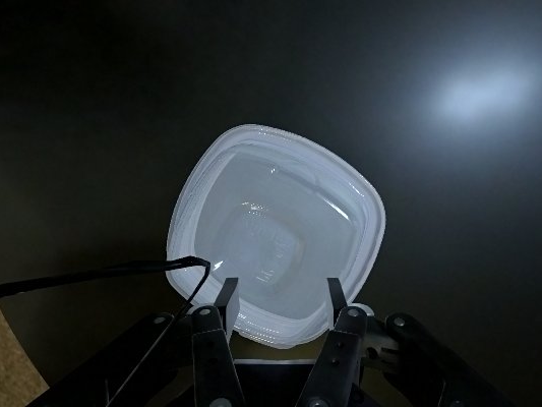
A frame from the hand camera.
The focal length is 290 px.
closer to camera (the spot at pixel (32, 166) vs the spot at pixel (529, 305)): The spot at pixel (529, 305).
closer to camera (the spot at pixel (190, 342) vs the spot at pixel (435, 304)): The spot at pixel (190, 342).
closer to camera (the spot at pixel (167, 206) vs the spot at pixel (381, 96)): The spot at pixel (381, 96).
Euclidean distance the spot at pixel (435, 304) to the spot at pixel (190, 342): 0.228 m.
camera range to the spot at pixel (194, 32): 0.285 m.
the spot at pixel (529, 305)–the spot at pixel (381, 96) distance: 0.222 m.
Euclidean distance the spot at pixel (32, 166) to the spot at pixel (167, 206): 0.168 m.
